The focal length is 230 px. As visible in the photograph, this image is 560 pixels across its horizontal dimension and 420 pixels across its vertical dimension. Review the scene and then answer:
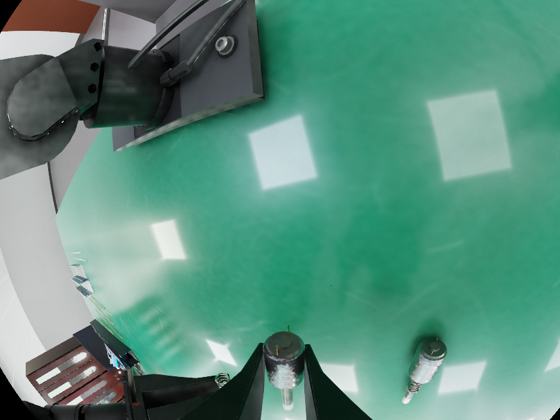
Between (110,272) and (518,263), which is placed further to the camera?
(110,272)

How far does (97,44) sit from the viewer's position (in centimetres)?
8.1

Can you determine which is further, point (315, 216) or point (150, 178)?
point (150, 178)

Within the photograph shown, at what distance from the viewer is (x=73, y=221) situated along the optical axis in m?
0.59

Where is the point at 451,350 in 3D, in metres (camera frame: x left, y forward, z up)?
(-0.131, 0.123, -0.112)

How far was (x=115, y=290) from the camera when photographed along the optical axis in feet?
1.53

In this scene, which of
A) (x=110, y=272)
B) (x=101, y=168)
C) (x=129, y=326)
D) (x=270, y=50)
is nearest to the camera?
(x=270, y=50)

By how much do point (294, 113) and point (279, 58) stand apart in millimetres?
42

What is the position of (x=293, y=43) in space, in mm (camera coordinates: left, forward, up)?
(-7, 125, 109)

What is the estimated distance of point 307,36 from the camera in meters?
0.12

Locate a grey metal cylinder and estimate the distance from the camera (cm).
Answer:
(281, 348), 9.7 cm

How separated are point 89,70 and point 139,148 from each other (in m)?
0.17

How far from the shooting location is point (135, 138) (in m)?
0.19

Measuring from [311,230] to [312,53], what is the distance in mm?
116

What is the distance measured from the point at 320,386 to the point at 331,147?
0.12 meters

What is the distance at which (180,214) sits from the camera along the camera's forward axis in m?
0.22

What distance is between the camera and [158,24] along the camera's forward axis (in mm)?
536

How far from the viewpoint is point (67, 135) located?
87 mm
